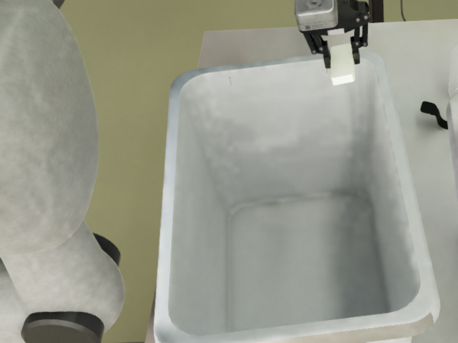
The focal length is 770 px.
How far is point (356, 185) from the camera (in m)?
1.228
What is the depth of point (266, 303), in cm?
111.1
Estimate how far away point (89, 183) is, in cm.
86.6
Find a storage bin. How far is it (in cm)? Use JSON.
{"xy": [262, 166], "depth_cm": 118.6}
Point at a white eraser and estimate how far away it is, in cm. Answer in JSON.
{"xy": [346, 60], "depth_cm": 99.1}
